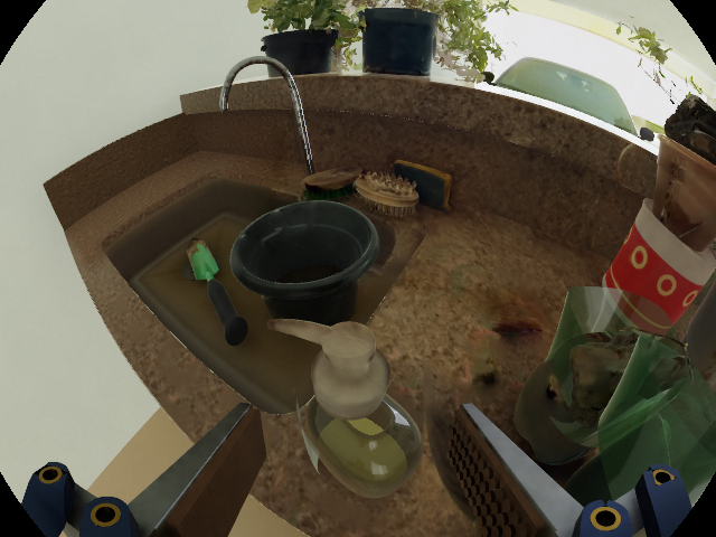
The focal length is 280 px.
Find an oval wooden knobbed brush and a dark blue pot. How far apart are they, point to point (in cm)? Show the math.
Oval wooden knobbed brush: at (383, 195), depth ≈ 44.1 cm
Dark blue pot: at (414, 38), depth ≈ 40.9 cm
Difference in the image plane ≈ 32.9 cm
Depth difference = 44.1 − 40.9 = 3.2 cm
Distance = √(difference in the image plane² + depth difference²) = √(32.9² + 3.2²) = 33.1 cm
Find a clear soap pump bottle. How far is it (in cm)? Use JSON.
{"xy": [380, 468], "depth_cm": 10.5}
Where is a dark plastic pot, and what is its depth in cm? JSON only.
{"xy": [300, 238], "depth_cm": 47.1}
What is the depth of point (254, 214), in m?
0.665
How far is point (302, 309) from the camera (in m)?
0.361
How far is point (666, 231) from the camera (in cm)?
19.0
